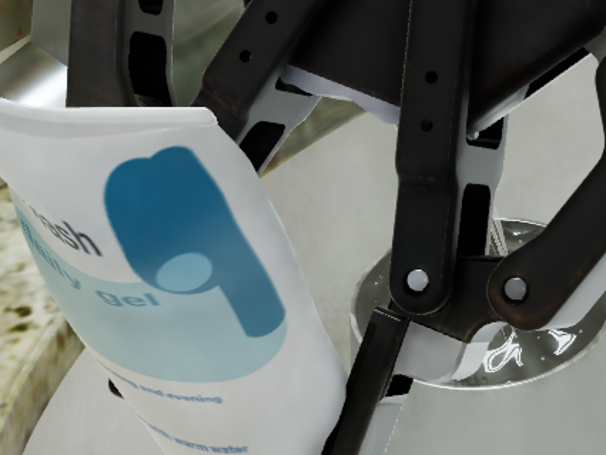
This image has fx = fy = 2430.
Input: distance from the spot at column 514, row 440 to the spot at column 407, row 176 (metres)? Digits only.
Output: 0.253
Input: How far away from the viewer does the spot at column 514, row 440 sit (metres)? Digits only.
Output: 0.695
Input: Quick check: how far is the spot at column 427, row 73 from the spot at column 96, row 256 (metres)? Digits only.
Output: 0.099
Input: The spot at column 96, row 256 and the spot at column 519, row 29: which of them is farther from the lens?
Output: spot at column 519, row 29
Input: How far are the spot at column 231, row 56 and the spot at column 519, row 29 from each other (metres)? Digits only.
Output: 0.056
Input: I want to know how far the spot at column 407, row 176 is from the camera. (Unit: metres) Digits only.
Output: 0.456
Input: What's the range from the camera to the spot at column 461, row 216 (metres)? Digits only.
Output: 0.479
